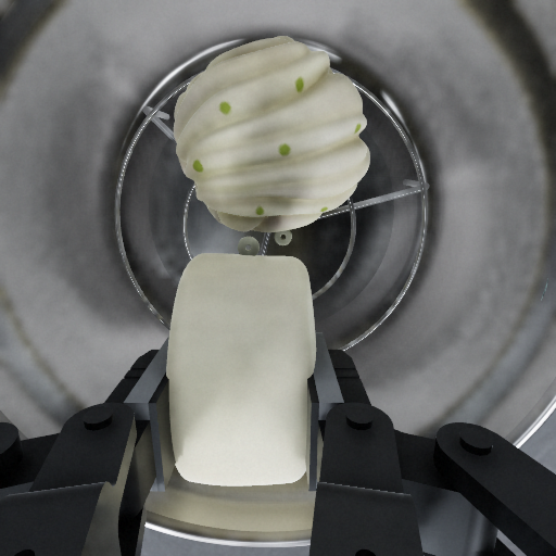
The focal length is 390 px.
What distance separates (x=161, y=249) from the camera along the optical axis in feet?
0.560

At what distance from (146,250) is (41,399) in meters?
0.077

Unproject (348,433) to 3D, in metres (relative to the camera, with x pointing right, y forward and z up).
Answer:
(0.012, 0.068, -0.027)

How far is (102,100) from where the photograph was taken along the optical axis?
0.432 feet

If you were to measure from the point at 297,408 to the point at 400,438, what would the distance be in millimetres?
22

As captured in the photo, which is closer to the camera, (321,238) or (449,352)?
(449,352)

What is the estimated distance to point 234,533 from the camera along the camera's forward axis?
107 millimetres

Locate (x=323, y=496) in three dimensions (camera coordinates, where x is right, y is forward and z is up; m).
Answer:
(0.006, 0.049, -0.027)

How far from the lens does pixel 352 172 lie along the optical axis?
4.16 inches

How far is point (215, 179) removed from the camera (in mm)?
105

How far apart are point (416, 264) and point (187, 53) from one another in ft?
0.377

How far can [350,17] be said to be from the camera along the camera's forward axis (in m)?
0.120

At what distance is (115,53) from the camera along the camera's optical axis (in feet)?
0.384

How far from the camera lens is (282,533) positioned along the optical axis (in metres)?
0.108

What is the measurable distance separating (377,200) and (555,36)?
0.065 m

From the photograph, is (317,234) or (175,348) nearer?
(175,348)

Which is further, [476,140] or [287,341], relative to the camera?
[476,140]

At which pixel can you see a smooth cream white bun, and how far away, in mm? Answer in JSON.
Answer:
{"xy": [256, 344], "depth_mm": 86}

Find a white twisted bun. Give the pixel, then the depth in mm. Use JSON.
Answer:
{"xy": [294, 153], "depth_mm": 99}

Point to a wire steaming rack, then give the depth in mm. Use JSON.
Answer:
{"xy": [401, 193], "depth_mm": 134}
